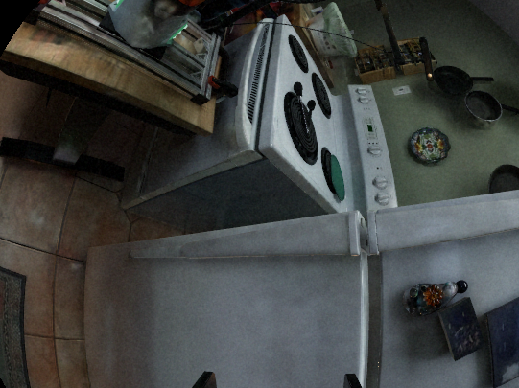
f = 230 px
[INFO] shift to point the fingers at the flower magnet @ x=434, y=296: 13.2 centimeters to the right, 4.8 centimeters up
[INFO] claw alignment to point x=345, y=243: 5.5 centimeters to the right, 9.7 centimeters up
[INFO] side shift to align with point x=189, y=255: 13.2 centimeters to the left
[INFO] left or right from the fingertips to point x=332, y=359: right
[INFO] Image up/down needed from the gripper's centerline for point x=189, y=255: up
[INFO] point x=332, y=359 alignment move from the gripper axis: 5.1 centimeters to the right, 2.4 centimeters down
